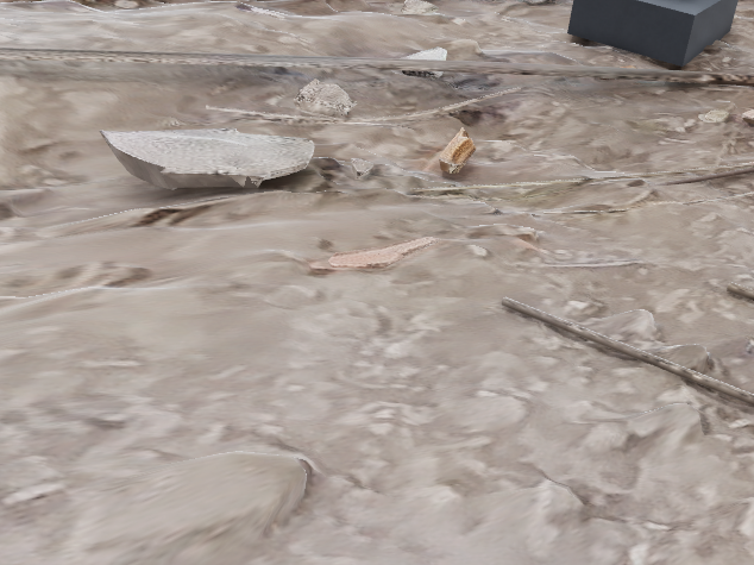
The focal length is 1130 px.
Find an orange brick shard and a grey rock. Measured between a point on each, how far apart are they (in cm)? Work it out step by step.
Orange brick shard: at (454, 149), depth ≈ 106.7 cm
Grey rock: at (186, 165), depth ≈ 99.9 cm
Difference in the image plane ≈ 24.7 cm
Depth difference = 106.7 − 99.9 = 6.8 cm
Straight-line distance = √(difference in the image plane² + depth difference²) = √(24.7² + 6.8²) = 25.6 cm
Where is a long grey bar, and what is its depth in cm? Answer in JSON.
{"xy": [26, 56], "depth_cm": 115.5}
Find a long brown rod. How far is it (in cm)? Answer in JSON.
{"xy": [659, 363], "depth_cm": 76.0}
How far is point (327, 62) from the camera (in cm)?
116.7
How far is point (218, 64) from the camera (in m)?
1.170
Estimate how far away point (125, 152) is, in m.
1.014
